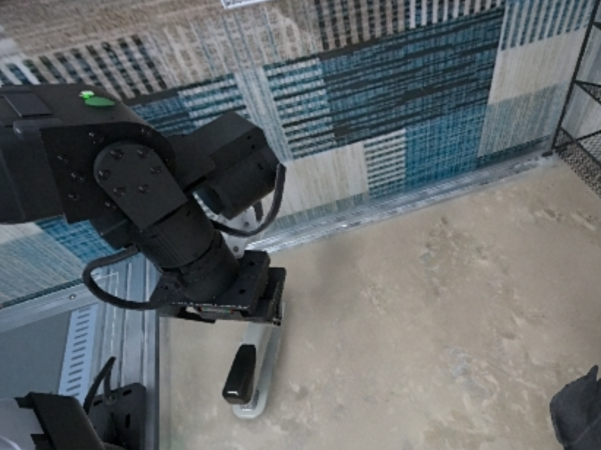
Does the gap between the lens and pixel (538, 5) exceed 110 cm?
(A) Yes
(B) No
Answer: (B) No
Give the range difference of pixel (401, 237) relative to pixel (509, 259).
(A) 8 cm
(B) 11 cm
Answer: (A) 8 cm
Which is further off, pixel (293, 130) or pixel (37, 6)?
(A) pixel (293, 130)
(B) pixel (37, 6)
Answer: (A) pixel (293, 130)
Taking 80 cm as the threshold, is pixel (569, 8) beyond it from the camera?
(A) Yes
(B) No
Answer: (B) No
